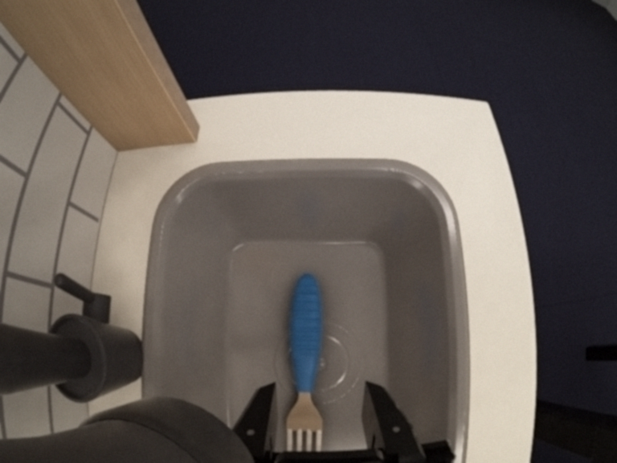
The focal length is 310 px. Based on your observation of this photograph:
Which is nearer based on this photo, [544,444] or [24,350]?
[24,350]

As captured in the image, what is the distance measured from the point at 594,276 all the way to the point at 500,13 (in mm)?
1216

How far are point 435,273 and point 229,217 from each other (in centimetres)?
14.4

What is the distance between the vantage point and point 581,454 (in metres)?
0.177

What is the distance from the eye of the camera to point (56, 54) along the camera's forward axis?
10.8cm

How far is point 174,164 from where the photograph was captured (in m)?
0.201

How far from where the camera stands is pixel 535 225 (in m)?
0.714

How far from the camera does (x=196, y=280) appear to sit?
20.1 centimetres

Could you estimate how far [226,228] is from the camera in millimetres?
225

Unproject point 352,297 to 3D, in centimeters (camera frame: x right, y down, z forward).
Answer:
(3.2, 4.9, 22.5)

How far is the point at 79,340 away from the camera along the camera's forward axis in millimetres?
120

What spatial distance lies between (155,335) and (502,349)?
0.209 m

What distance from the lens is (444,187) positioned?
0.190 metres

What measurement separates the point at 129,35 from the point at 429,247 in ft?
0.673

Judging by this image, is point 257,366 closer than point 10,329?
No

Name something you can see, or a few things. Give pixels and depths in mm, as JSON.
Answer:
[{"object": "blue fork", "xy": [303, 414], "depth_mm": 194}]

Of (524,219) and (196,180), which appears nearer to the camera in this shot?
(196,180)

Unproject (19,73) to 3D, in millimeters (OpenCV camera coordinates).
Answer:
(-152, -83, 99)
